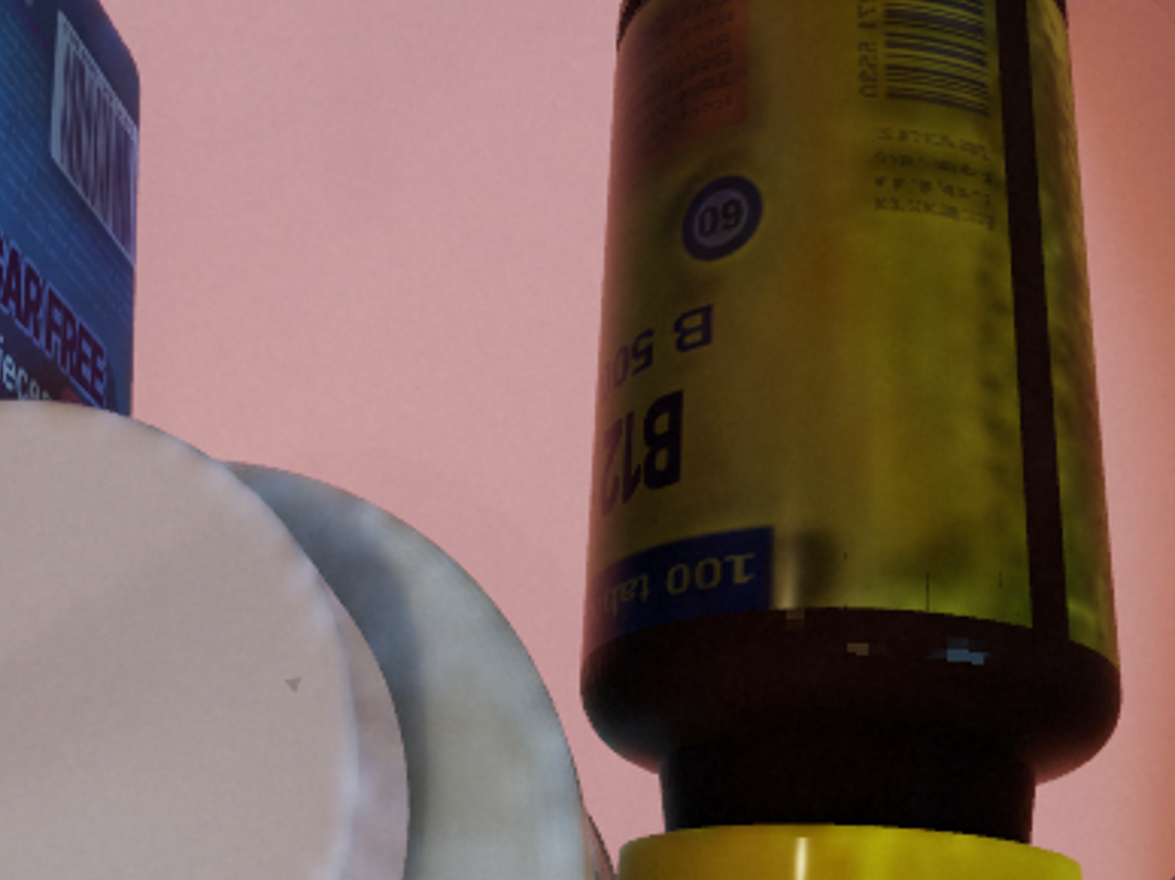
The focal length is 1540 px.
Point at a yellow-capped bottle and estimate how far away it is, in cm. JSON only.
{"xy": [830, 301], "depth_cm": 13.0}
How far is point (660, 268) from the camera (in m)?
0.141
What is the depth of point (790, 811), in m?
0.123
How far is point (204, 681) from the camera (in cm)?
7.0
